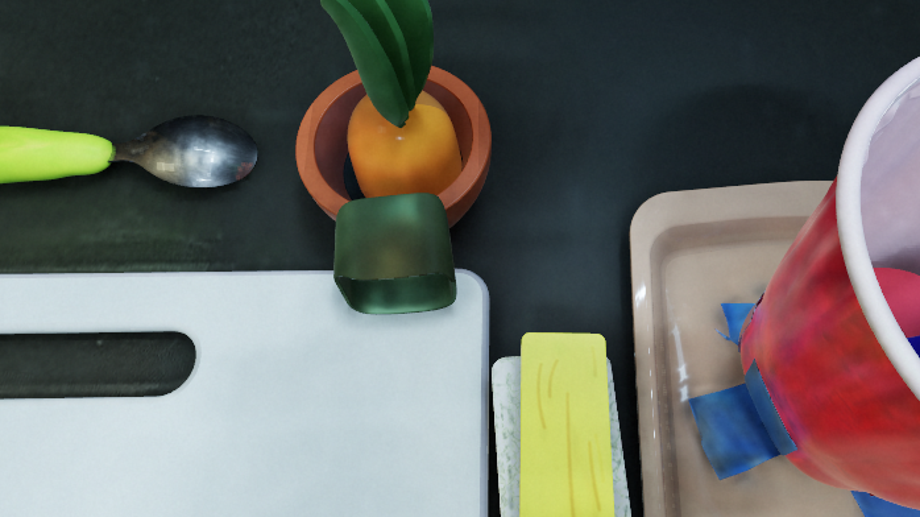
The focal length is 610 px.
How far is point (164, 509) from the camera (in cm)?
18.5
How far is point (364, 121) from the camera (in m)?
0.196
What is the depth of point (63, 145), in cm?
22.8
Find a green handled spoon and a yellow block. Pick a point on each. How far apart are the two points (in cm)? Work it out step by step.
Green handled spoon: pixel (50, 152), depth ≈ 22.7 cm
Yellow block: pixel (554, 369), depth ≈ 17.7 cm
Gap across the image ≈ 19.6 cm
Depth gap = 22.7 - 17.7 = 5.0 cm
Distance = sqrt(gap across the image^2 + depth gap^2) = sqrt(19.6^2 + 5.0^2) = 20.2 cm
